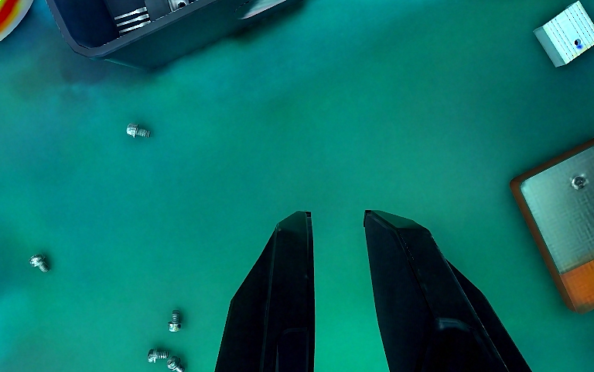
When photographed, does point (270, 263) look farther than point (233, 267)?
No

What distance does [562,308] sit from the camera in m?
0.15

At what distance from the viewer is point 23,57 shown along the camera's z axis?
0.14m

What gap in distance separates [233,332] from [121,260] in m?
0.11

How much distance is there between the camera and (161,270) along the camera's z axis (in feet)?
0.50

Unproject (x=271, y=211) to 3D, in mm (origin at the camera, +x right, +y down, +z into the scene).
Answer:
(-11, 11, 146)

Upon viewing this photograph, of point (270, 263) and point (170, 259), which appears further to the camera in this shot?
point (170, 259)

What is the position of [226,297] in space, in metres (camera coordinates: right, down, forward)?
(-0.031, 0.049, 0.152)

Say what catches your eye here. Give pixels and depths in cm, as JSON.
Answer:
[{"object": "silver screw", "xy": [39, 260], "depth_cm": 14.8}, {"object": "white heat sink", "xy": [564, 35], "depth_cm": 12.8}]

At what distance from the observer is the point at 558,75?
0.443 ft

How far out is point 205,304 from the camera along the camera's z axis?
0.15m

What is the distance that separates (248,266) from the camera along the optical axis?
0.15 m

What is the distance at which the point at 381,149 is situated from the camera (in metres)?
0.14

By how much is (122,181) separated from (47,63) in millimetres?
56

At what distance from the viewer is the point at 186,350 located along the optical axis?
6.15 inches

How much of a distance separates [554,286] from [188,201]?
0.16 meters

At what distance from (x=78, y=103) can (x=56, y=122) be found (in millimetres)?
13
